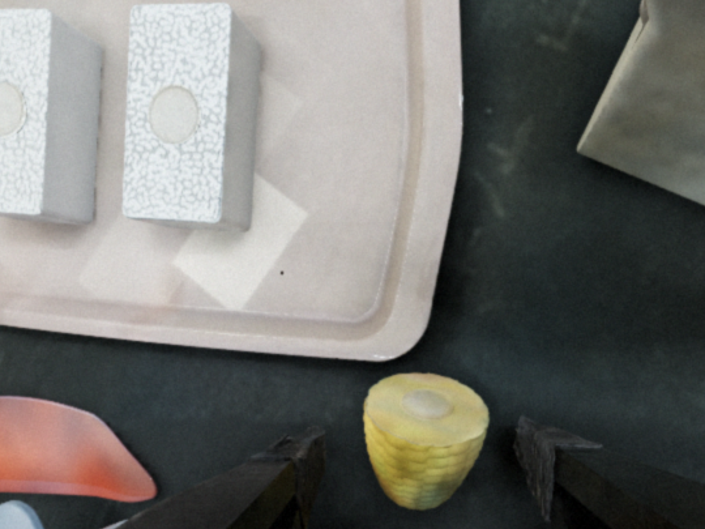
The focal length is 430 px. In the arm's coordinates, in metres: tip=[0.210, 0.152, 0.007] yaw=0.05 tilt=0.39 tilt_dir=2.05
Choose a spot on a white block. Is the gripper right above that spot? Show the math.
White block: pixel (22, 120)
Spot straight below the gripper: (424, 416)
Offset right in the picture ≈ -0.137 m
Offset up in the picture ≈ 0.107 m
Picture right, in the arm's axes = (cos(yaw), sin(yaw)) = (cos(0.05), sin(0.05)) = (0.999, 0.050)
Picture up, in the arm's axes = (-sin(yaw), cos(yaw)) = (-0.050, 0.999)
Move = offset right × picture right + offset up × picture up = -0.137 × (0.999, 0.050) + 0.107 × (-0.050, 0.999) = (-0.142, 0.100) m
Goal = tip + move = (0.210, 0.152) + (-0.142, 0.100) = (0.068, 0.252) m
Length of the move = √((-0.142)² + 0.100²) = 0.174 m
Lined up (within 0.02 m)? 0.174 ≥ 0.02, so no
